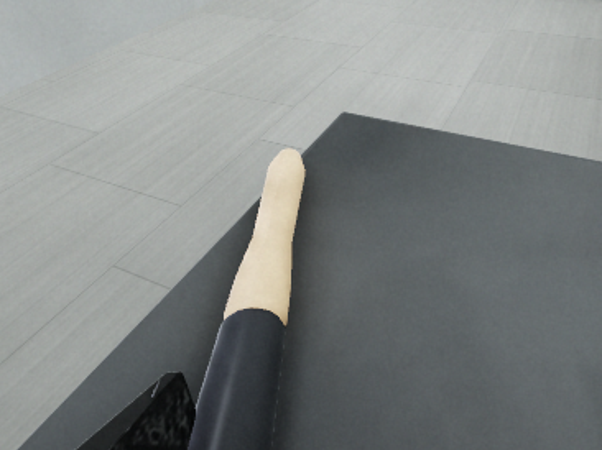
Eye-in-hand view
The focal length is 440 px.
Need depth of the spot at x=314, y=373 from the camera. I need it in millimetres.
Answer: 142
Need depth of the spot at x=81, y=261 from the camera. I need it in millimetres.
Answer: 1346
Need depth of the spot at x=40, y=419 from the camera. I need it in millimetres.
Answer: 1055
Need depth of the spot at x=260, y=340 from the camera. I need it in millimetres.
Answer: 133
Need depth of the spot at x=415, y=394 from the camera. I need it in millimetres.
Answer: 130
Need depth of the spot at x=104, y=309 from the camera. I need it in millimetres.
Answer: 1214
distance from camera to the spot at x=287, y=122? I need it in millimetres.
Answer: 1664
